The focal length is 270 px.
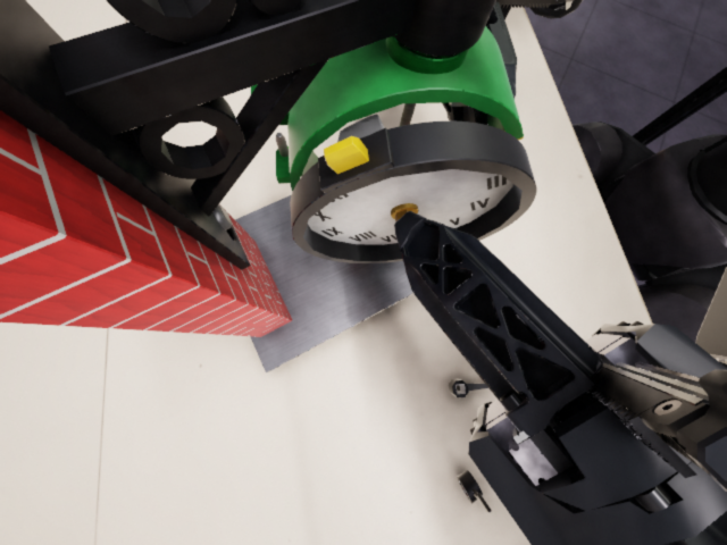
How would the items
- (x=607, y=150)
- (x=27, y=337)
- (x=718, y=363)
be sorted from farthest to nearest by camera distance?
(x=607, y=150)
(x=27, y=337)
(x=718, y=363)

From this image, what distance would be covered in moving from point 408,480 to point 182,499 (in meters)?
0.143

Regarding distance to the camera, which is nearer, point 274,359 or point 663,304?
point 274,359

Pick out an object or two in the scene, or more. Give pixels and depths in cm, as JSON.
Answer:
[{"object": "dial", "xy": [352, 211], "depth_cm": 11.6}]

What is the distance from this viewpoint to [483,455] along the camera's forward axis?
0.077 meters

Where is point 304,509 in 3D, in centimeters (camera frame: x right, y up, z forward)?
(-3.7, -15.0, 17.3)

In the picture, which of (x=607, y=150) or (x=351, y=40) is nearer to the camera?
(x=351, y=40)

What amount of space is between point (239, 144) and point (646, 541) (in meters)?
0.129

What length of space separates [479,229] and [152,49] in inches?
5.14

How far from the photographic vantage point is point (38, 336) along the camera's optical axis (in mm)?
192

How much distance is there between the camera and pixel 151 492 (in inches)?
6.78

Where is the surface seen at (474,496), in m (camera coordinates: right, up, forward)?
(0.067, -0.136, 0.166)

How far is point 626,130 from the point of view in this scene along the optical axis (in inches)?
48.09

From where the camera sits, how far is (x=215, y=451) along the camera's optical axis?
17.9 cm

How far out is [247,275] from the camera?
129 millimetres

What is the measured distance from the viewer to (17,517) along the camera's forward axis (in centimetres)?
16.6

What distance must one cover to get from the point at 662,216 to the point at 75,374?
0.537 metres

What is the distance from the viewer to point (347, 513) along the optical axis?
174mm
